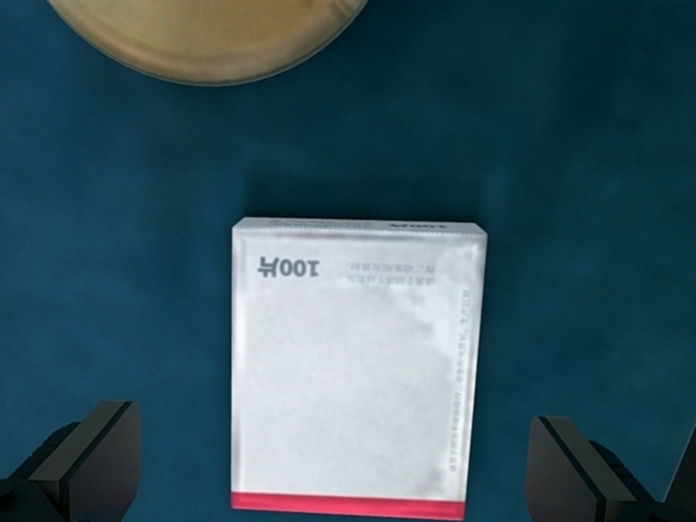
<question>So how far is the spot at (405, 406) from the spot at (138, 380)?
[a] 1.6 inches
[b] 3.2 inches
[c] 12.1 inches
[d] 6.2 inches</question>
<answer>[b]</answer>
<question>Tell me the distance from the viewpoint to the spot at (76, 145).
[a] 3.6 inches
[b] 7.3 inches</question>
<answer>[b]</answer>
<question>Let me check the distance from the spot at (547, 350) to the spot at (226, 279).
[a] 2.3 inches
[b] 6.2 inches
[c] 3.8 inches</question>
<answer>[c]</answer>
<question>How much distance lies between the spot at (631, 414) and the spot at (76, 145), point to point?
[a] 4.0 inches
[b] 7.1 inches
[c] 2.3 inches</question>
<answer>[b]</answer>
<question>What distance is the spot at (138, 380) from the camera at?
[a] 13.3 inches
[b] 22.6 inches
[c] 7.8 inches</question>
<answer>[c]</answer>
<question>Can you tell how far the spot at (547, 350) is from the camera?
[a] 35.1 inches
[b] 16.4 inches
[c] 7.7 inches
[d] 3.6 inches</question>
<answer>[c]</answer>
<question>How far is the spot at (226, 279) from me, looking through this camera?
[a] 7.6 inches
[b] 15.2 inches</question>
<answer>[a]</answer>
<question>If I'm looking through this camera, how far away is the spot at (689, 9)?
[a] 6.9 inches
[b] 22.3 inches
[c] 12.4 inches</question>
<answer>[a]</answer>
